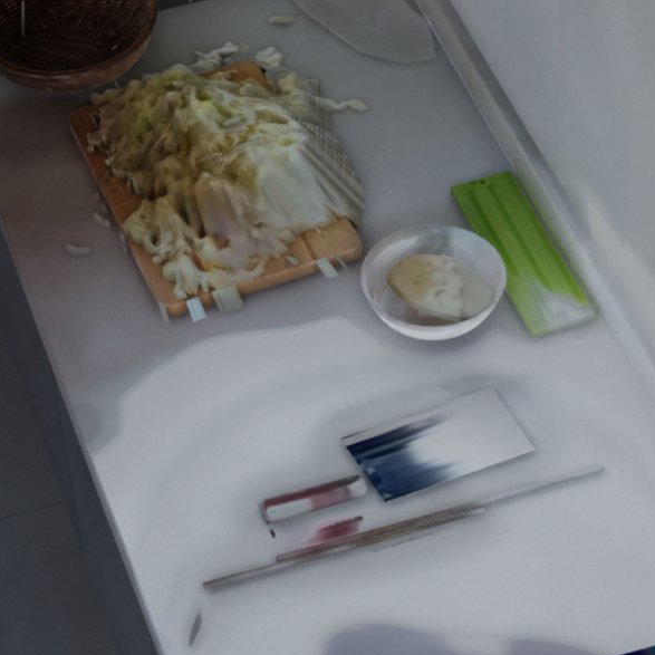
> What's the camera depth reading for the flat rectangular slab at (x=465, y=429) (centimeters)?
It's roughly 269 cm from the lens.
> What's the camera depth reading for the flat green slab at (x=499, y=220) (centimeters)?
It's roughly 289 cm from the lens.
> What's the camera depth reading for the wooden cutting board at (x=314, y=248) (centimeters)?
It's roughly 286 cm from the lens.
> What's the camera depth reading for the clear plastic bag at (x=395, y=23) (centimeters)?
It's roughly 313 cm from the lens.
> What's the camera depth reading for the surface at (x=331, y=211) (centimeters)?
It's roughly 289 cm from the lens.
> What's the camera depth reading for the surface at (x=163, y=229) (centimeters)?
It's roughly 286 cm from the lens.
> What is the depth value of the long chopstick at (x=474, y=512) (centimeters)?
Close to 261 cm.
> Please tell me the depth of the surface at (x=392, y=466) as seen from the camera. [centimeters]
I'd say 265 cm.
